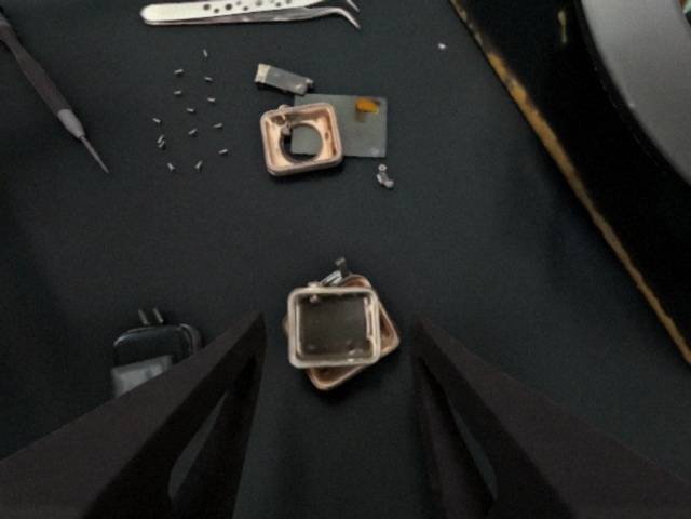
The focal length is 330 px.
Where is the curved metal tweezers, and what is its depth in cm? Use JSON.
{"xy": [294, 11], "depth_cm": 18.8}
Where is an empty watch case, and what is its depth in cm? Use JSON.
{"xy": [347, 318], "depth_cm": 14.4}
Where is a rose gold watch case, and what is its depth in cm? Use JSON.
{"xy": [271, 123], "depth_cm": 17.5}
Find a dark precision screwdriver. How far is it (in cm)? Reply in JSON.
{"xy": [73, 124], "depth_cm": 16.9}
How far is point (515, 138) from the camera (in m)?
0.180
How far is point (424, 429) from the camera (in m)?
0.098
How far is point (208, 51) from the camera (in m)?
0.185
